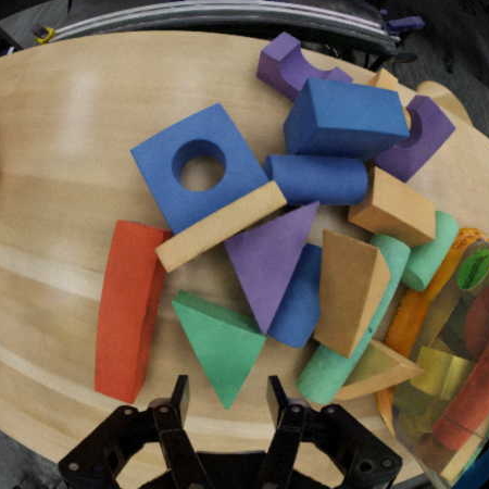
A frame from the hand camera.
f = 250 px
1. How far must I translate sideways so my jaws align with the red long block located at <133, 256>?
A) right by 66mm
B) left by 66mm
B
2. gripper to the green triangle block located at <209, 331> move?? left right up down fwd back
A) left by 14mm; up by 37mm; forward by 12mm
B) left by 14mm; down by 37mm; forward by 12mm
A
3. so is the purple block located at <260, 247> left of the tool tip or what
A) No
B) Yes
A
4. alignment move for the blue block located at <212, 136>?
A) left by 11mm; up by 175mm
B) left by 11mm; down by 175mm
A
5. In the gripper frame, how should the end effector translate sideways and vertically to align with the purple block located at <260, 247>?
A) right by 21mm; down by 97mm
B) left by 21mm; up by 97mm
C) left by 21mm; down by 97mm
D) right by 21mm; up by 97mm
D
